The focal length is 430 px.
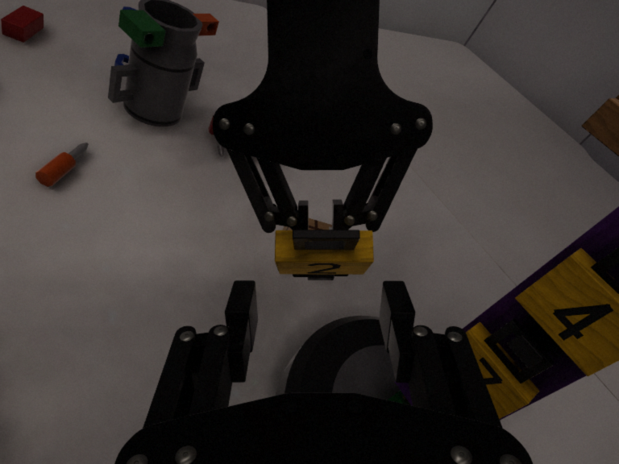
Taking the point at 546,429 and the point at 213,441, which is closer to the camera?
the point at 213,441

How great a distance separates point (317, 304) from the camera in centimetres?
35.2

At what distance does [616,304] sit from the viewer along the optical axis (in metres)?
0.145

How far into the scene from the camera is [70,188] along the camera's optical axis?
1.078 feet

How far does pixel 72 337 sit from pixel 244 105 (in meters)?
0.184

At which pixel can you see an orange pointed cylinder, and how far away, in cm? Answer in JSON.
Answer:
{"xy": [60, 167], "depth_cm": 32.2}

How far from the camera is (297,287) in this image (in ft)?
1.169

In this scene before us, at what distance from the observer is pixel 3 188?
0.306m

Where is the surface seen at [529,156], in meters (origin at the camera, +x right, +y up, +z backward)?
(0.394, 0.135, -0.774)

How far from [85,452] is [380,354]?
184 millimetres

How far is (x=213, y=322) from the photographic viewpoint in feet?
0.997

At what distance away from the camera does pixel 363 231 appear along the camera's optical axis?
0.159 metres

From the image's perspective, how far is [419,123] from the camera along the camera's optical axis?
17.5 cm

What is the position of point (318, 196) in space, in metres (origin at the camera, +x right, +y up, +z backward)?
(0.010, 0.036, -0.448)

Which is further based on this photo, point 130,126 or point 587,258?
point 130,126

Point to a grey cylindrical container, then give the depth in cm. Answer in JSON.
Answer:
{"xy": [168, 77], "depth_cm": 38.1}

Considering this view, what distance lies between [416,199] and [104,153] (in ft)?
1.126

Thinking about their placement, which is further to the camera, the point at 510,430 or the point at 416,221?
the point at 416,221

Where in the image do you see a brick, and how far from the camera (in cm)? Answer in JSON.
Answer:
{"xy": [24, 20], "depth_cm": 41.4}

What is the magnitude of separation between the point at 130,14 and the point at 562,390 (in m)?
0.501
